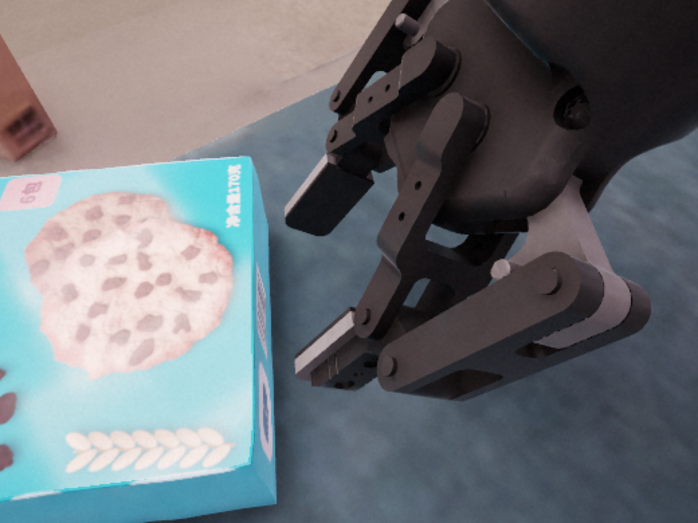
Q: How far does the spot at pixel (689, 28) sit from the spot at pixel (600, 325)?
[1] 9.8 cm
[2] 5.4 cm
A: 2
Q: Depth-wise, the spot at pixel (689, 28) or the spot at pixel (357, 427): which comes first?
[1] the spot at pixel (357, 427)
[2] the spot at pixel (689, 28)
A: 2
Q: Camera-to-spot at pixel (273, 89) range?
[1] 616.7 cm
[2] 76.4 cm
[3] 307.5 cm
[4] 153.3 cm
A: 4
Q: How far apart are the spot at pixel (98, 232) and the spot at pixel (273, 89) in real space, point to point?
[1] 64.6 cm
[2] 96.6 cm
[3] 144.5 cm
A: 3
Q: Which of these is closer to the viewer: the spot at pixel (120, 479) or the spot at pixel (600, 325)?
[1] the spot at pixel (120, 479)
[2] the spot at pixel (600, 325)
A: 2
Q: Along the viewing direction, how far away is the spot at pixel (235, 305)?
[1] 27.4 cm
[2] 17.6 cm
A: 2
